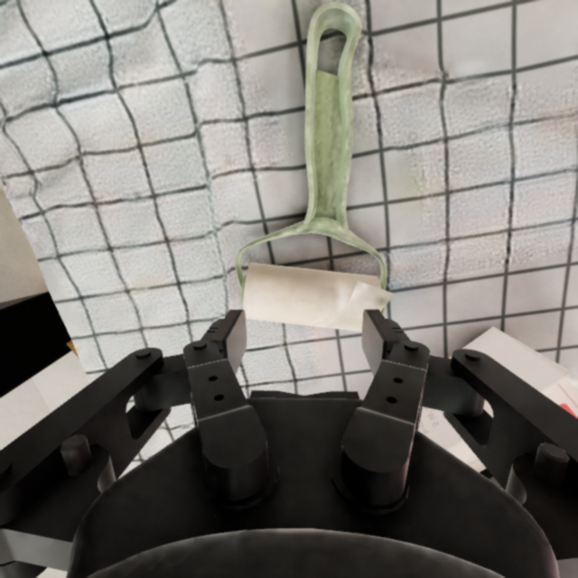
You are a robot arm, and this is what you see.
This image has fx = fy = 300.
Relative to where the gripper currently aims, the point at column 417, row 148 lies 0.084 meters to the right and 0.098 meters up.
Relative to where the gripper currently aims, the point at column 410, row 95 lies 0.074 meters to the right and 0.133 meters up.
With respect to the fingers, the point at column 495, row 311 is located on the right.
